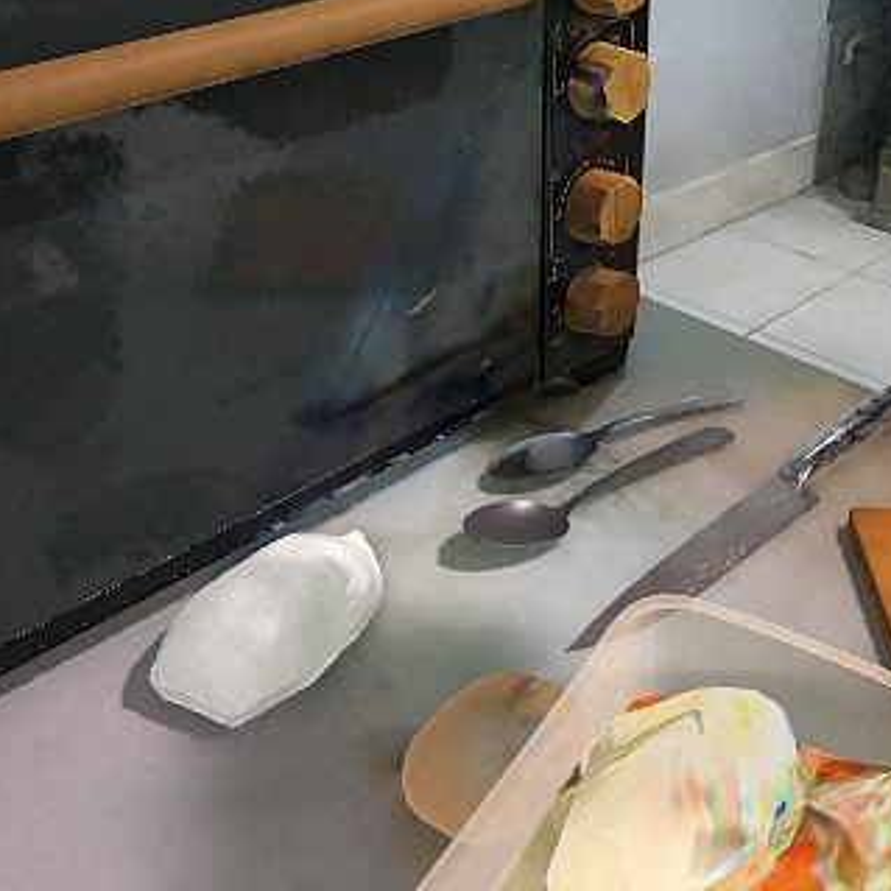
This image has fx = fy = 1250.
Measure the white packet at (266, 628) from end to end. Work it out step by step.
Actual span ≈ 12.5 cm
Edges: (162, 695), (376, 558)
Span in the image = √((376 - 162)² + (695 - 558)²) = 254 px
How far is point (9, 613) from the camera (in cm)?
54.5
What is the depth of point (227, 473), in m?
0.61
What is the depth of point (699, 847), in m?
0.41
